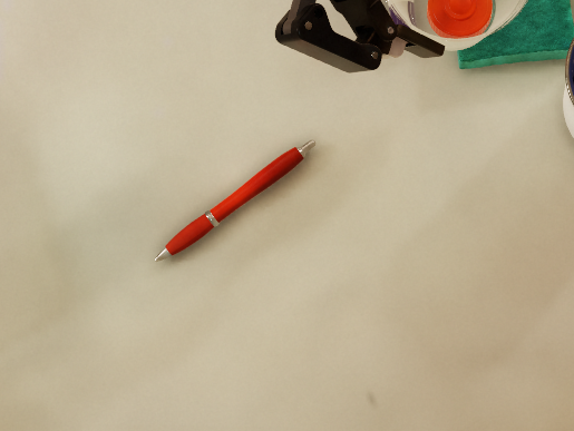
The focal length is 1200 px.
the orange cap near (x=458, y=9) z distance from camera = 74cm
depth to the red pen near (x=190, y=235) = 83cm
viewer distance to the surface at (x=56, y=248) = 85cm
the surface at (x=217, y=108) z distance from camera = 85cm
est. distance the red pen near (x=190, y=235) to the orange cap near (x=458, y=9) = 24cm
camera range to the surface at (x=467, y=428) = 79cm
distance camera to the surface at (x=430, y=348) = 80cm
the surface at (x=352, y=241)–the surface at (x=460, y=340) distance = 10cm
